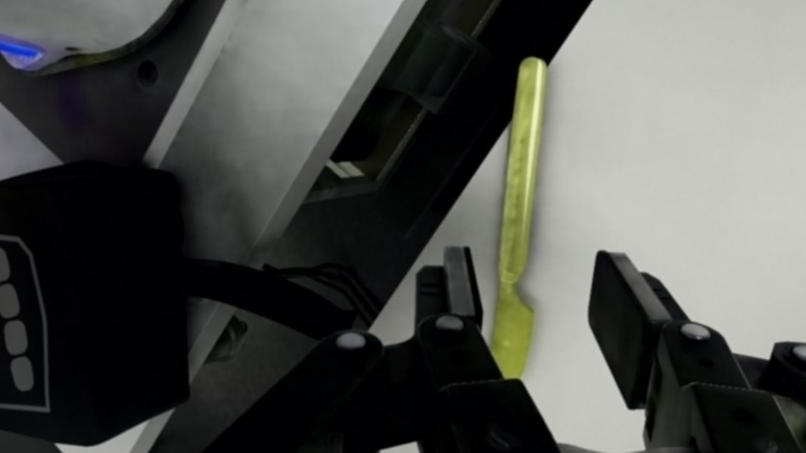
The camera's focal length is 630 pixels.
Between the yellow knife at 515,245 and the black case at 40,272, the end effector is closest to the yellow knife.
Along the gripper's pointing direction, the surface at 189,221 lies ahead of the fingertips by eighteen centimetres.
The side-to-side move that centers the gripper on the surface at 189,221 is sixteen centimetres left.
